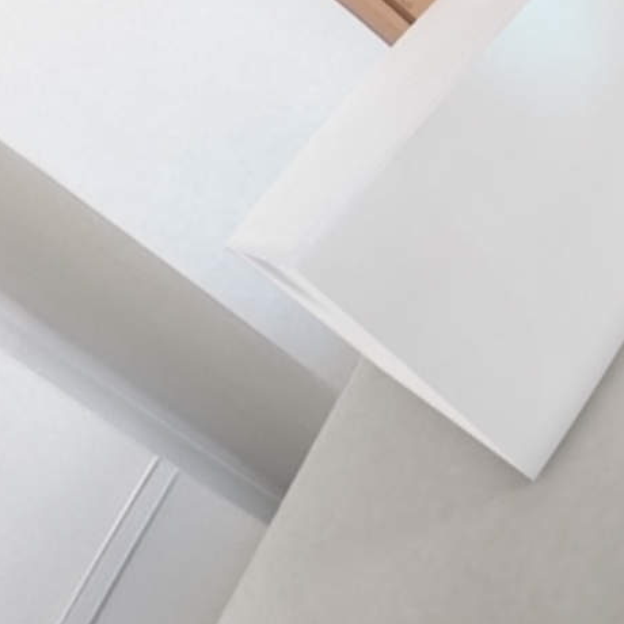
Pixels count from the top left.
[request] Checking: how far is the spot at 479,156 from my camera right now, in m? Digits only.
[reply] 0.224
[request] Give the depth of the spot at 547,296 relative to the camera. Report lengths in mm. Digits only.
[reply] 237
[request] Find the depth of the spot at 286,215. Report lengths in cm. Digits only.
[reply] 30.3
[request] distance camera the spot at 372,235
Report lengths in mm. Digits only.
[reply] 215
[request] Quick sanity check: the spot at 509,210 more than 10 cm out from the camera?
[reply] yep
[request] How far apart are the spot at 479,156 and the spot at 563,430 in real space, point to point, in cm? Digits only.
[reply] 11.3
